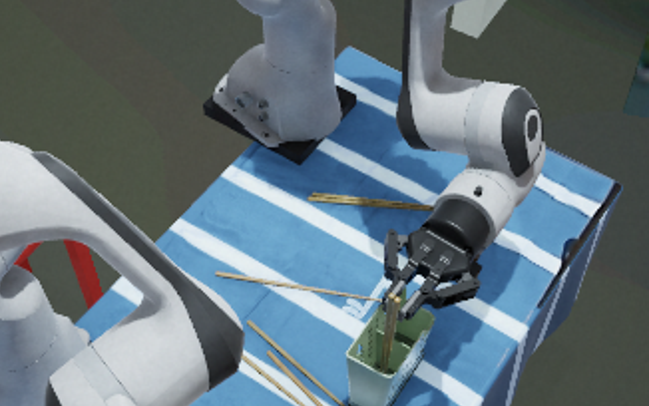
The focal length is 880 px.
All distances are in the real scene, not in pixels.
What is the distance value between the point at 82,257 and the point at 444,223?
3.290ft

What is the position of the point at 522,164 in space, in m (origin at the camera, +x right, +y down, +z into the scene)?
(0.244, -0.048, 1.089)

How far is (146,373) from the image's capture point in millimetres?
717

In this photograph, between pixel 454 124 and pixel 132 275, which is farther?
pixel 454 124

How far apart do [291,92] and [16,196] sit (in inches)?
31.16

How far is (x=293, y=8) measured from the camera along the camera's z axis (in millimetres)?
1221

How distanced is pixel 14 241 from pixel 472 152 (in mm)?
617

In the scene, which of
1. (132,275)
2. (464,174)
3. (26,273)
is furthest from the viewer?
(464,174)

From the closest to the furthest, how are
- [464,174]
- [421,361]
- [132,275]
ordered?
[132,275] → [464,174] → [421,361]

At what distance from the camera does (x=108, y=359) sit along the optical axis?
0.721 metres

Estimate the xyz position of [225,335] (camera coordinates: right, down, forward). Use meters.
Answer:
(-0.084, 0.112, 0.739)

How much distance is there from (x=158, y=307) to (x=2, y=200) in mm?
162

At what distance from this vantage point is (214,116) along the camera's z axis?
4.970ft

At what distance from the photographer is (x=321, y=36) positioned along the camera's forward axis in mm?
1321

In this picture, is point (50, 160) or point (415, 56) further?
point (415, 56)

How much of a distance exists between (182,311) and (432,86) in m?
0.518

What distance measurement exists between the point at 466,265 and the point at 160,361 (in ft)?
1.463

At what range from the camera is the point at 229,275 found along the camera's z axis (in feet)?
4.328

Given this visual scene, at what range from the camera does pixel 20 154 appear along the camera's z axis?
0.668 m

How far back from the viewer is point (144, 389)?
28.15 inches

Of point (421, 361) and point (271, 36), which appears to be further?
point (271, 36)

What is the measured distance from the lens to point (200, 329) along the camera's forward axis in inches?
28.76

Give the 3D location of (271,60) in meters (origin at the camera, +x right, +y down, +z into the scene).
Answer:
(-0.082, -0.220, 1.370)
